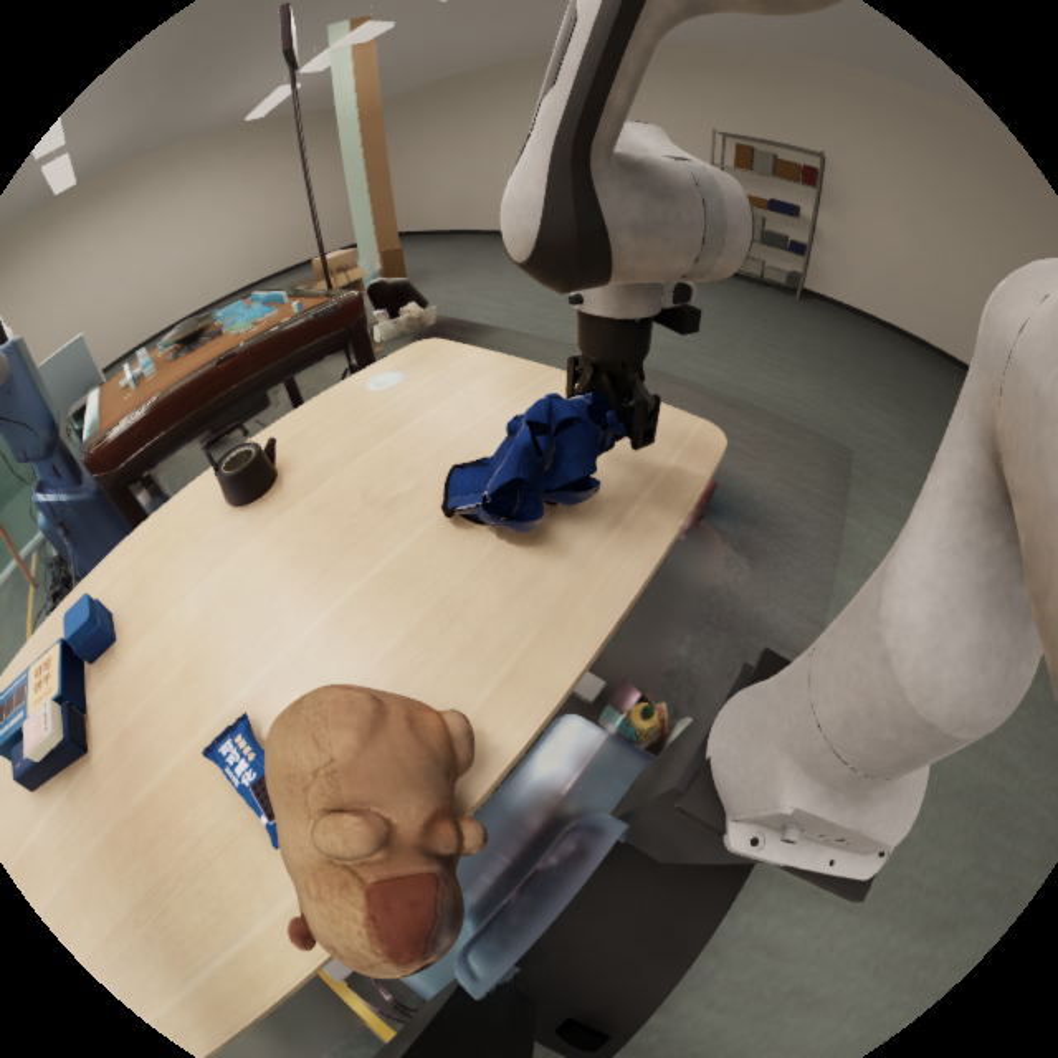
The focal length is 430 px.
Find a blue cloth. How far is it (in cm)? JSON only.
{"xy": [559, 467], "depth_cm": 43.0}
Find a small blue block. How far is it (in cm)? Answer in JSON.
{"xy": [88, 632], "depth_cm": 33.4}
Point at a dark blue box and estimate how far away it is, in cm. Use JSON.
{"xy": [83, 724], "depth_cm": 28.2}
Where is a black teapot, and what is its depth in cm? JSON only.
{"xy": [255, 468], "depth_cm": 52.2}
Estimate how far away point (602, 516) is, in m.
0.49
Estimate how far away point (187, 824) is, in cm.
24.5
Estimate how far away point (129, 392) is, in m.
0.92
